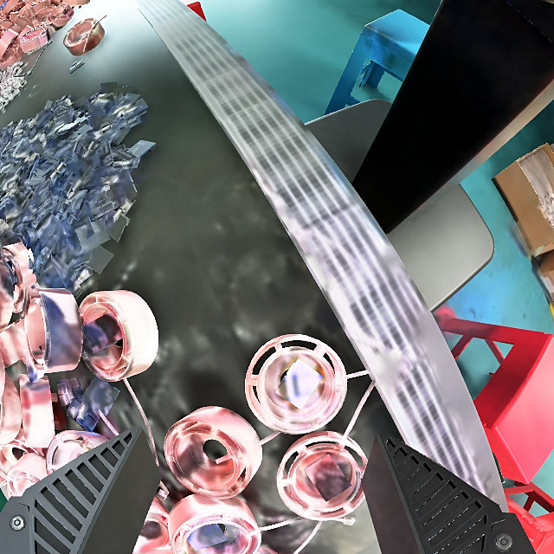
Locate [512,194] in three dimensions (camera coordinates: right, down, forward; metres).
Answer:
(1.042, -0.365, 0.926)

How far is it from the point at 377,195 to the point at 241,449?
0.55 m

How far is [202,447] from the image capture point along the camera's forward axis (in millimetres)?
152

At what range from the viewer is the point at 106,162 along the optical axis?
188 millimetres

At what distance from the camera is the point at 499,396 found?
0.45 meters

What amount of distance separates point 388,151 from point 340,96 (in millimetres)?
632

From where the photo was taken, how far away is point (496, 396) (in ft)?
1.51

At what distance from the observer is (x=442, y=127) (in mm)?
303

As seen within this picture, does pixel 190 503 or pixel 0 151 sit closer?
pixel 190 503

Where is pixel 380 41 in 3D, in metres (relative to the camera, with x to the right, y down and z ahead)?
(0.306, -0.694, 0.606)

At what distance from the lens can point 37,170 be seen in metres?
0.18

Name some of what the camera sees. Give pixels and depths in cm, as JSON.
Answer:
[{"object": "pink short cylinder", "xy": [54, 303], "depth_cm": 13.5}, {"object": "pink round component", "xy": [312, 377], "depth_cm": 15.0}, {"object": "cardboard box", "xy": [531, 228], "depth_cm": 89.8}]

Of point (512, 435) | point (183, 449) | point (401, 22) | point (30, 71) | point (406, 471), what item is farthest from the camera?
point (401, 22)

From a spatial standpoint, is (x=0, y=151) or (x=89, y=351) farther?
(x=0, y=151)

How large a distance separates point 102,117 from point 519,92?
0.41m

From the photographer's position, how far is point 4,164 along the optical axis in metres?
0.19

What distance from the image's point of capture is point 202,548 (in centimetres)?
11.6
